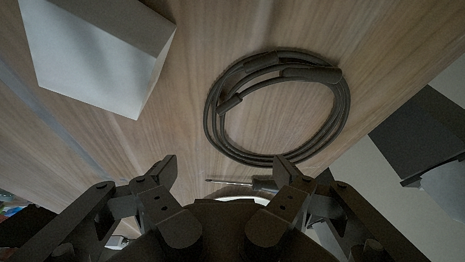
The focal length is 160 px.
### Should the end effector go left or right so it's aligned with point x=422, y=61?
right

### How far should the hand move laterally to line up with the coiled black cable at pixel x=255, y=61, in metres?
right: 0.03 metres

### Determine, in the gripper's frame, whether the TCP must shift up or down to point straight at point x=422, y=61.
up

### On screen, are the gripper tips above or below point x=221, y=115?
below

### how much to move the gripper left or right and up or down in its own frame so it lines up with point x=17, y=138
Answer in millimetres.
left: 328 millimetres, down: 10 millimetres

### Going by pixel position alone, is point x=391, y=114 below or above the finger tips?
above

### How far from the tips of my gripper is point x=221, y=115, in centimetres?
approx. 7 centimetres

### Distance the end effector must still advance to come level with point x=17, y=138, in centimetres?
approx. 12 centimetres

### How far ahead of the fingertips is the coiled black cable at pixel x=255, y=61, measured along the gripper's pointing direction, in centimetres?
approx. 3 centimetres

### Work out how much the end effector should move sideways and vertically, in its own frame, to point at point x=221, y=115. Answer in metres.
left: 0.01 metres, up: 0.03 metres

